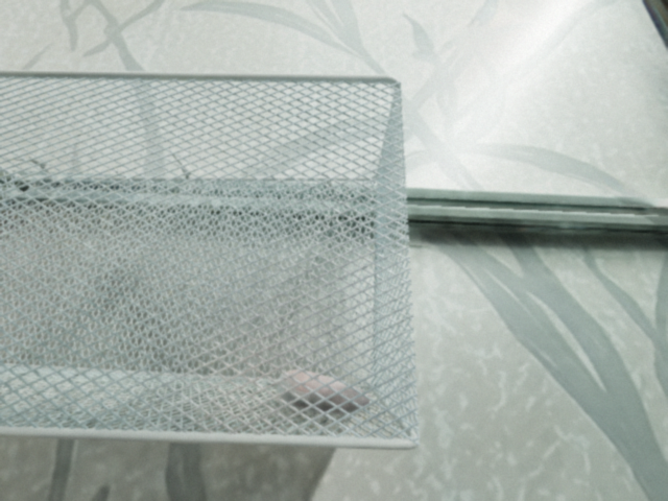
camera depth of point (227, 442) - 9.4 centimetres
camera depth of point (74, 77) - 13.8 centimetres
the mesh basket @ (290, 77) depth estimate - 13.5 centimetres
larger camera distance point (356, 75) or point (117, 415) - point (356, 75)
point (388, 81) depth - 13.5 centimetres
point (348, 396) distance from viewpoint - 11.5 centimetres
